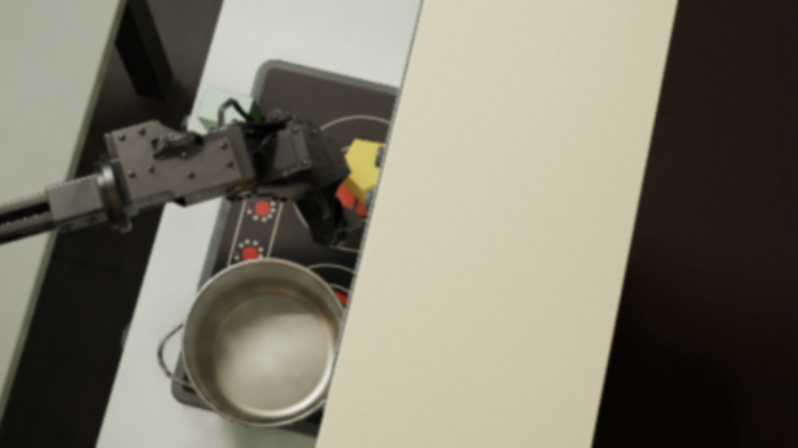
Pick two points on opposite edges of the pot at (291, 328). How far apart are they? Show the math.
Actual span ≈ 12.0 cm
Opposite edges: (213, 410), (315, 273)
Span in the image = √((315 - 213)² + (410 - 273)²) = 171 px
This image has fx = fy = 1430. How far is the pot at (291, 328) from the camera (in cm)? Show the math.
Depth = focal length · actual span / span in the image = 1430 · 12.0 / 171 = 100.4 cm
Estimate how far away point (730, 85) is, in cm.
168.5
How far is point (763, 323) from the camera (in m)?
1.611
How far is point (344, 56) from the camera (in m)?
1.128
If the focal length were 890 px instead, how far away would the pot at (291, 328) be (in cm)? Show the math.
Depth = focal length · actual span / span in the image = 890 · 12.0 / 171 = 62.5 cm
